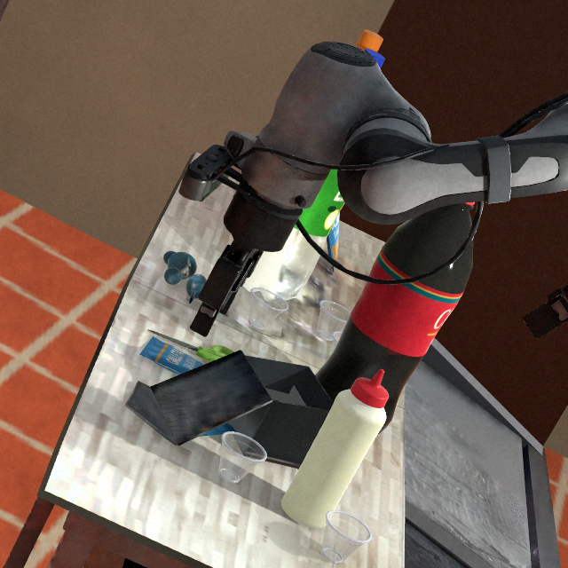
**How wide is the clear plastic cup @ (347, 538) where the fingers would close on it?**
5 centimetres

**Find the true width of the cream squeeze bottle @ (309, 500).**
5 centimetres

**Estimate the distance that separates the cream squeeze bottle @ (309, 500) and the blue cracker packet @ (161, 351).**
31 centimetres

